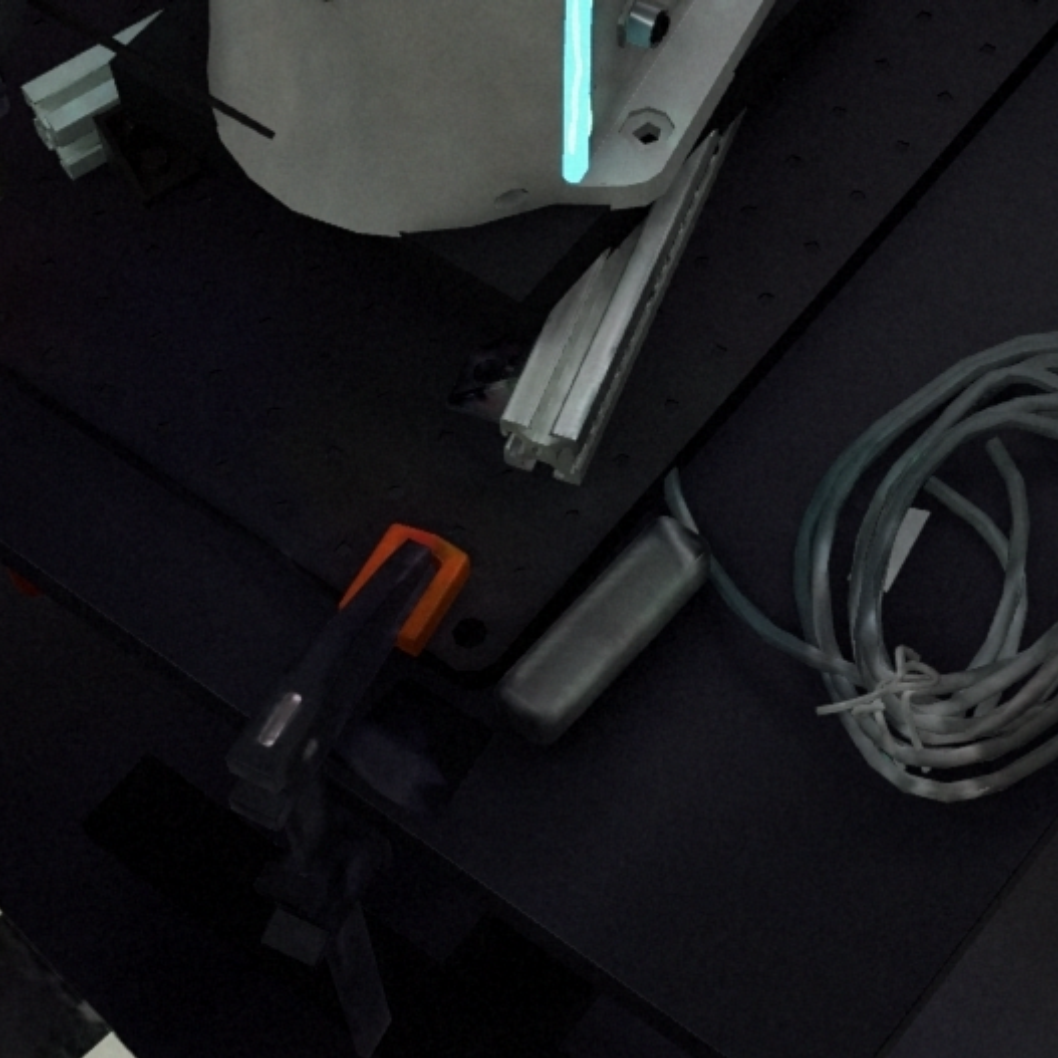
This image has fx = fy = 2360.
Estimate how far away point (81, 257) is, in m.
0.792
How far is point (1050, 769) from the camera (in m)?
0.695
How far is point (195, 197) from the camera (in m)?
0.799
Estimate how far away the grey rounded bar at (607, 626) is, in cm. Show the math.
Actual size ≈ 8.2 cm
Endpoints: (512, 727), (696, 533)
Size in pixels = sqrt((696 - 512)^2 + (727 - 533)^2) = 267 px
Depth = focal length * actual size / size in pixels = 2360 * 8.2 / 267 = 72.5 cm
